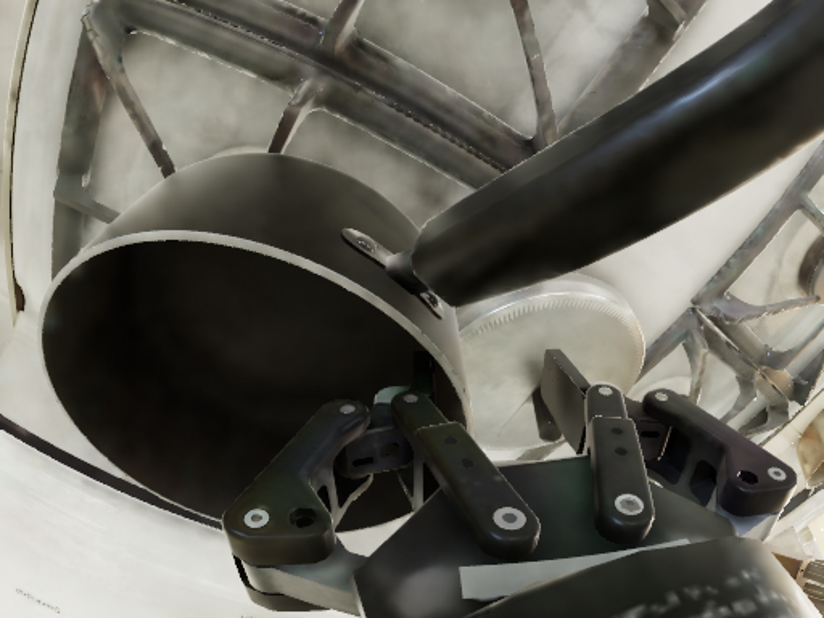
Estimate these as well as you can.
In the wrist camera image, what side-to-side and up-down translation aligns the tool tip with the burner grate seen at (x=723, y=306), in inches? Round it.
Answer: 7 inches right; 0 inches up
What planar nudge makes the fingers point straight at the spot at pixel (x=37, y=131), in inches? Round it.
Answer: 10 inches left; 5 inches up
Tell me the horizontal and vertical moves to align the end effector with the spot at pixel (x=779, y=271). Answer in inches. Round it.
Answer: 11 inches right; 1 inch up
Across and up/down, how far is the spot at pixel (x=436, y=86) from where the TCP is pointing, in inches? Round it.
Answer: 1 inch left; 5 inches up
